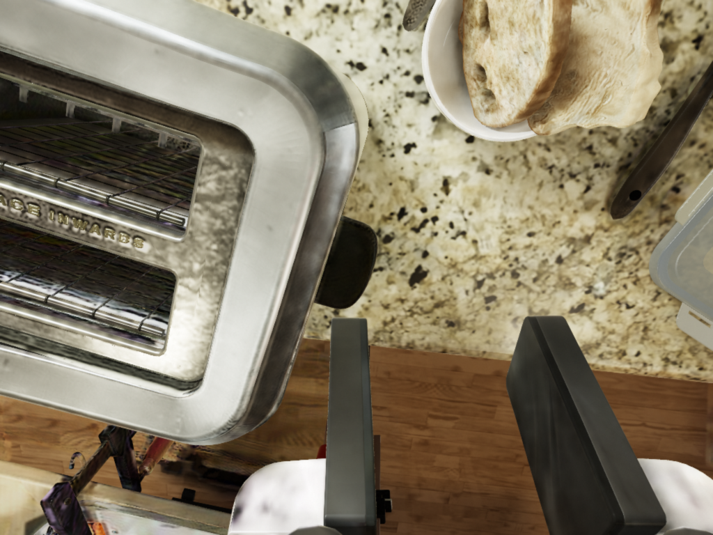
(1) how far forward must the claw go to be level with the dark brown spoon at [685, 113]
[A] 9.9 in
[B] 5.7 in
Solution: [A]
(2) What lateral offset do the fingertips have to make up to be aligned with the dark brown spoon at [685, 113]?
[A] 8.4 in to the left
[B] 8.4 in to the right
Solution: [B]
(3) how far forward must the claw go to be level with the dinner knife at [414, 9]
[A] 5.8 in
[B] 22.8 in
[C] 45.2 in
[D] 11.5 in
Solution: [D]
